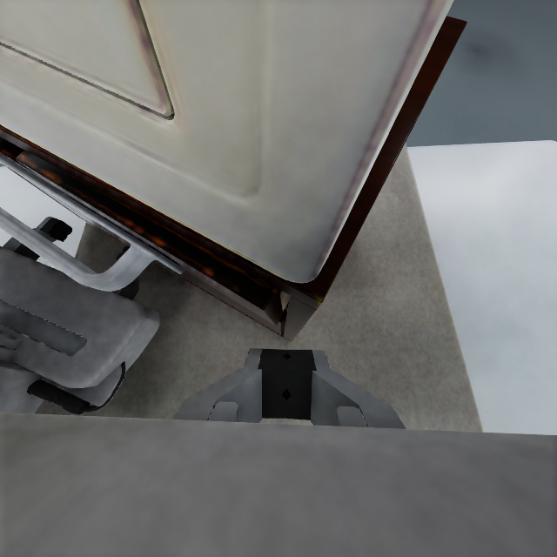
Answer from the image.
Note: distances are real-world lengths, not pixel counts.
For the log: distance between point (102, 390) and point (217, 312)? 5.2 inches
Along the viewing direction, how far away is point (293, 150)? 1.3 inches
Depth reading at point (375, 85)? 0.9 inches
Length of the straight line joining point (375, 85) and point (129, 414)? 13.0 inches
